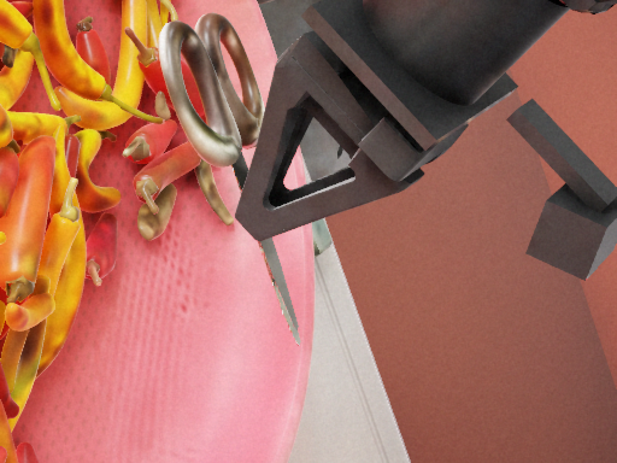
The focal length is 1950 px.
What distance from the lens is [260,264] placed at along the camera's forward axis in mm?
876

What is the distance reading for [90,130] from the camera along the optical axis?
0.805m

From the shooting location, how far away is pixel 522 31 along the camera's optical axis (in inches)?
27.30

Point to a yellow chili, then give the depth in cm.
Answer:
(21, 30), 73.5 cm

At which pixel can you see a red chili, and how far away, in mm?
[170,168], 846 mm

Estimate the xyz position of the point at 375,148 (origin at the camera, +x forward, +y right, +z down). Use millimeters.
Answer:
(699, 24, -30)

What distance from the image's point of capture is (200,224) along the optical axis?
87.6 cm

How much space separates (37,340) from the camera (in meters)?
0.724

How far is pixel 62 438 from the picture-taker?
75.8 cm

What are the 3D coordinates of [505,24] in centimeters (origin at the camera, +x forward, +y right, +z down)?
(68.9, 7.0, -7.3)

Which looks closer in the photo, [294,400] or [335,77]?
[335,77]

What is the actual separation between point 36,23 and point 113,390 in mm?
153

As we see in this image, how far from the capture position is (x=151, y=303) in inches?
32.82

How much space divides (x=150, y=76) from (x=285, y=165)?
0.107 m

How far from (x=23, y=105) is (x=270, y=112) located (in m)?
0.115

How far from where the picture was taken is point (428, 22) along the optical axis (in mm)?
693

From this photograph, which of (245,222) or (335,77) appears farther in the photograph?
(245,222)

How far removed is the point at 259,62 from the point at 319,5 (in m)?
0.200

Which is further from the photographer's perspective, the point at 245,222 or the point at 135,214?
the point at 135,214

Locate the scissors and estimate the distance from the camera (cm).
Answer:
(228, 135), 75.6 cm
